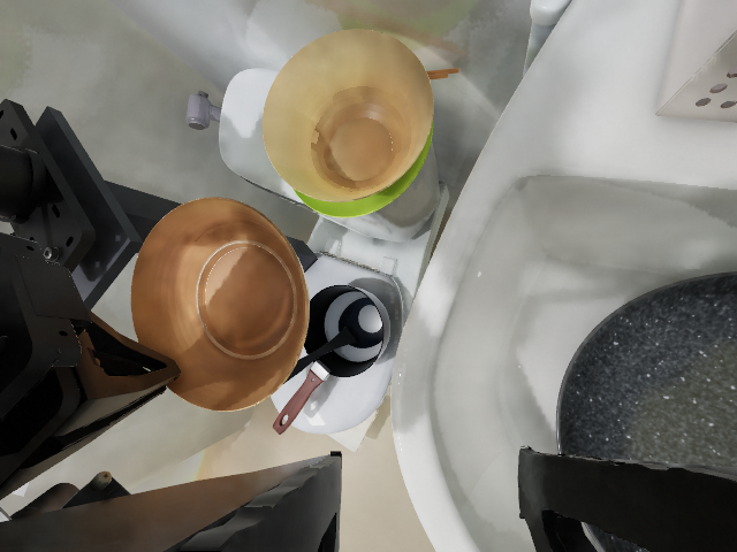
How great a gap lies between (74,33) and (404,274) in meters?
0.67

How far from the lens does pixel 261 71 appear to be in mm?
483

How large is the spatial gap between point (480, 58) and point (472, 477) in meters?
0.37

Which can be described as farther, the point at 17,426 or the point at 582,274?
the point at 582,274

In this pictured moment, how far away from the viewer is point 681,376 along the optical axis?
24.6 centimetres

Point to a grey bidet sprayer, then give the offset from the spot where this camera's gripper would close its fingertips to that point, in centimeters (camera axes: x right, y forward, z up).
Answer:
[202,117], offset (-33.4, 53.6, 35.4)

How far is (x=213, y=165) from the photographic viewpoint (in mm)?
727

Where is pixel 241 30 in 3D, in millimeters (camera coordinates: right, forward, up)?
(-169, 423, 326)

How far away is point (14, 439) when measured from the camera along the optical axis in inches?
4.53

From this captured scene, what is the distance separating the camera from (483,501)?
21.9cm

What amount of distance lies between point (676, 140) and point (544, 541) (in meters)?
0.21

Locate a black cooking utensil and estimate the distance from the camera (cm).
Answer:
(347, 337), 68.4 cm

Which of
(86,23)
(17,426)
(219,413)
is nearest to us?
(17,426)

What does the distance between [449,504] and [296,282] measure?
167 mm

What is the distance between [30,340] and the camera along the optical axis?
96mm

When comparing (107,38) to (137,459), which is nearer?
(107,38)

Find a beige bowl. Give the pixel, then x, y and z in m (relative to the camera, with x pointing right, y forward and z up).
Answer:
[355, 104], at (-0.016, 0.380, 0.205)

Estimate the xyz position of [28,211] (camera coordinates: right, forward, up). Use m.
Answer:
(-0.304, 0.284, 0.058)

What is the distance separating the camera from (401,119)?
36.3cm

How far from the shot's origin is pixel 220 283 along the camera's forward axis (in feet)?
0.72
